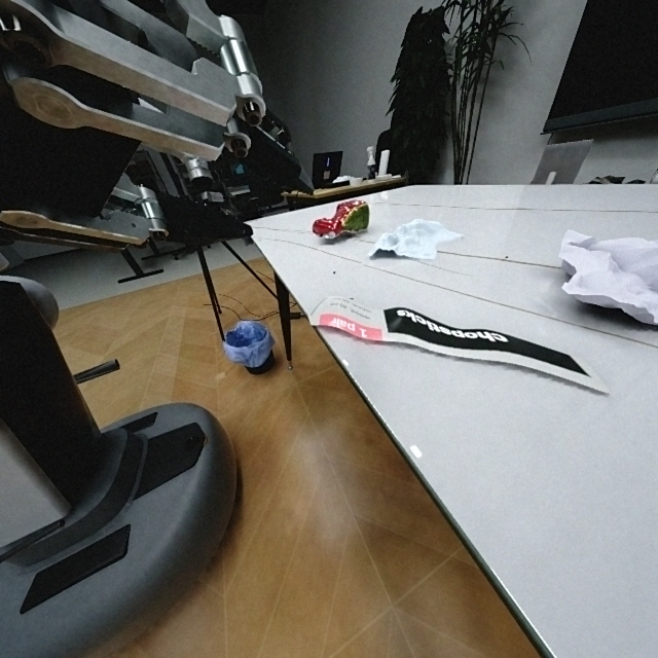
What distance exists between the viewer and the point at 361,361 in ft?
0.529

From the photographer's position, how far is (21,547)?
381 mm

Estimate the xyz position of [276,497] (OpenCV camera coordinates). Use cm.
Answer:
(-18.2, 57.8, 74.3)

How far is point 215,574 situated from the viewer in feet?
2.019

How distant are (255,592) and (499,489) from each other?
84.5 cm

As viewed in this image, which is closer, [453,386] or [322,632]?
[453,386]

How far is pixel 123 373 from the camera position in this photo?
139.2 centimetres

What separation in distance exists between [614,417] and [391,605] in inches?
30.07

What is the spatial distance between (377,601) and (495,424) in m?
0.761

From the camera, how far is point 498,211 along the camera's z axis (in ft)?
1.441

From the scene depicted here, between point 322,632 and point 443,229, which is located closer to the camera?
point 443,229

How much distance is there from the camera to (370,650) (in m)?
0.487

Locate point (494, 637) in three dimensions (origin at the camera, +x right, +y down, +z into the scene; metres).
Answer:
(0.365, 0.683, 0.478)

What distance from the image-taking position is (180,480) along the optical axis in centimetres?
56.6

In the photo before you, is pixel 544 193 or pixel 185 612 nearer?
pixel 544 193

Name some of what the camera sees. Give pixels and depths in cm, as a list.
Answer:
- pale blue crumpled tissue [413,233]: 34.0 cm
- crumpled white paper [599,279]: 17.2 cm
- crushed red can [351,211]: 41.4 cm
- trash bin [242,343]: 125.0 cm

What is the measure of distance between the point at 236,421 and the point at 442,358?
1069 mm

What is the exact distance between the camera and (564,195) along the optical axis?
46.4 cm
